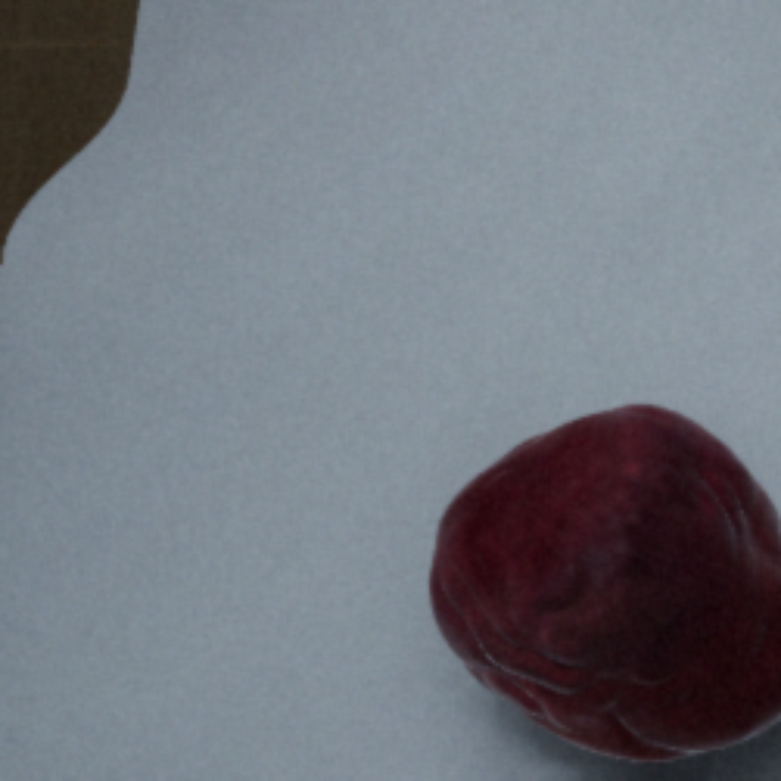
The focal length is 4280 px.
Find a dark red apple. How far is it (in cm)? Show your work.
Position in the image: (602, 614)
Edge pixels: (549, 433), (687, 755)
Span in the image = √((687 - 549)² + (755 - 433)²) = 350 px
Real span ≈ 7.5 cm
Distance = focal length × real span / span in the image = 4280 × 7.5 / 350 = 91.7 cm
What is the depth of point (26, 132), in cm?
227.8
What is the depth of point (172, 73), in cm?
110.0
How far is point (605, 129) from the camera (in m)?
1.08
